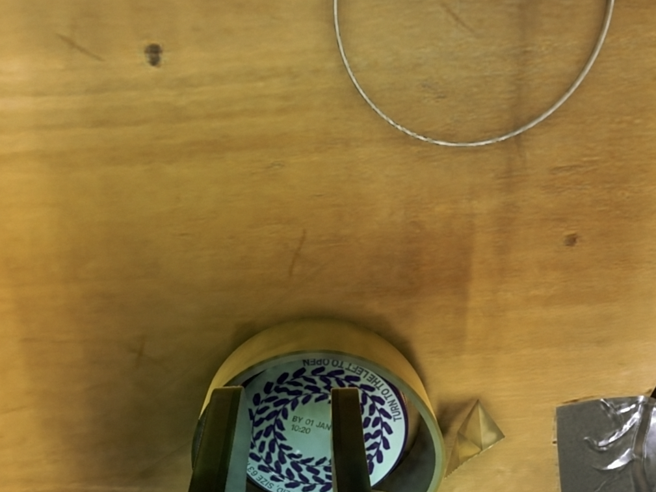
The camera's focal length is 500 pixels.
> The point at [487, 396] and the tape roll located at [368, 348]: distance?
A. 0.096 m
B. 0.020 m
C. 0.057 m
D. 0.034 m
C.
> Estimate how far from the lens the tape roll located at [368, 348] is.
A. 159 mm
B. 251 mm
A.
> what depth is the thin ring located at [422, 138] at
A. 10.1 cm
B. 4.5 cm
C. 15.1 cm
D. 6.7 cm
C.
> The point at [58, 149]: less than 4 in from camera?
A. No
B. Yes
A.
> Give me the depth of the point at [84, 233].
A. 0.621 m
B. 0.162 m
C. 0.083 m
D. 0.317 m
B.
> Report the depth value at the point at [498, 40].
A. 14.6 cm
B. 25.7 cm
A.
